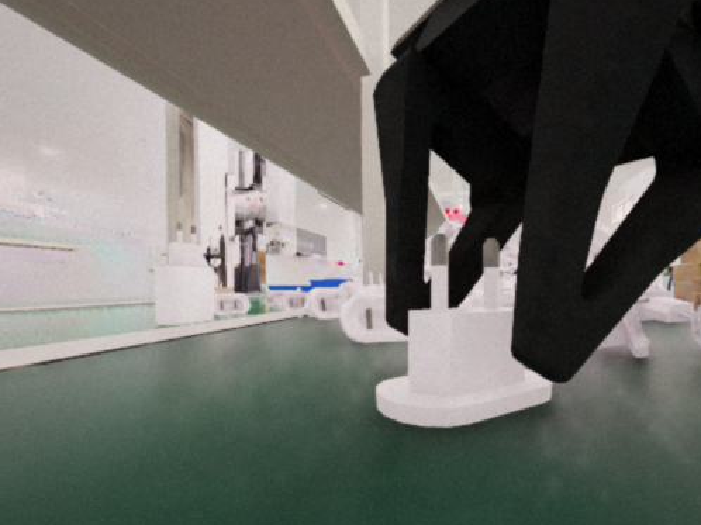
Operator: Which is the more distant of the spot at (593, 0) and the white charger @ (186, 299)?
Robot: the white charger @ (186, 299)
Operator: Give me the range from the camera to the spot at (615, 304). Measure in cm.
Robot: 6.6 centimeters
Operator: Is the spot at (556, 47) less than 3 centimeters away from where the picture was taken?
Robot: no
